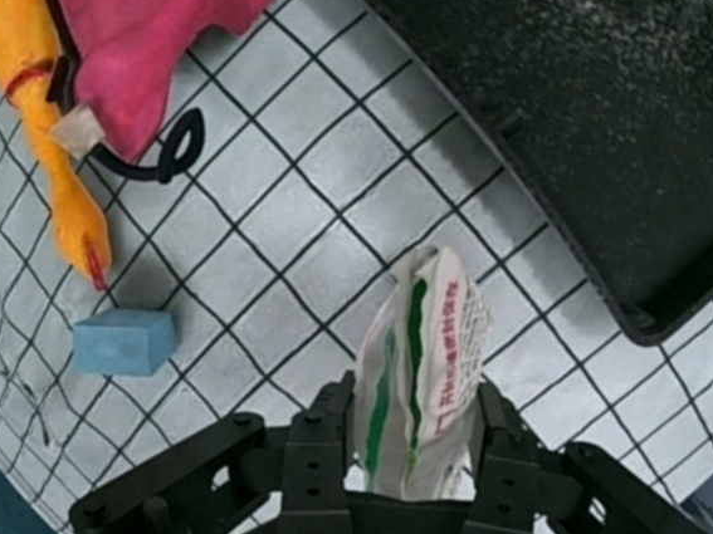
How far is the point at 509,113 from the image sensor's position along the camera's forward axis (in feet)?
0.67

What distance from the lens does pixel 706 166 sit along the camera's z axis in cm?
20.3

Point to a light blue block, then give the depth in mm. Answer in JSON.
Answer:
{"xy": [135, 351], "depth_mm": 213}

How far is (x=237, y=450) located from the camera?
0.330 feet

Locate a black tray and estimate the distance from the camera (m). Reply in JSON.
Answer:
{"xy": [552, 10], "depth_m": 0.207}

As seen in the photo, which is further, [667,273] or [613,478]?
[667,273]

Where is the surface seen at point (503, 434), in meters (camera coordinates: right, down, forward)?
(0.038, 0.043, 0.107)

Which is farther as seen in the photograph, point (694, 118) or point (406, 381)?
point (694, 118)

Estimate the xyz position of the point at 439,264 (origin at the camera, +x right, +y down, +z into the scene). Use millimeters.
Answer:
(17, -1, 95)

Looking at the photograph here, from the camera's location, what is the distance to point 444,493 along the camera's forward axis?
126mm

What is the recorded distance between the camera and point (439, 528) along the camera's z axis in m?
0.07

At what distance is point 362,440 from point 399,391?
0.135ft

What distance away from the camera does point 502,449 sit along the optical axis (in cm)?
10.0

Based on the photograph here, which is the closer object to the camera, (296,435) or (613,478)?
(613,478)

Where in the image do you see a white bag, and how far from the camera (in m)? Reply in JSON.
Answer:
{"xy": [439, 377], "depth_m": 0.097}

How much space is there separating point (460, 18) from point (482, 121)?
74 millimetres

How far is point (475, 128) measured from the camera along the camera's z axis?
0.22 m

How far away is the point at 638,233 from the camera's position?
0.22 metres

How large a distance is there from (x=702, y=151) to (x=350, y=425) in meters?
0.24

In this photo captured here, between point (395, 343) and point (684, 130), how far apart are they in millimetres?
223

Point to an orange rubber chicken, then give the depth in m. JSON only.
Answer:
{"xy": [25, 74], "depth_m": 0.221}
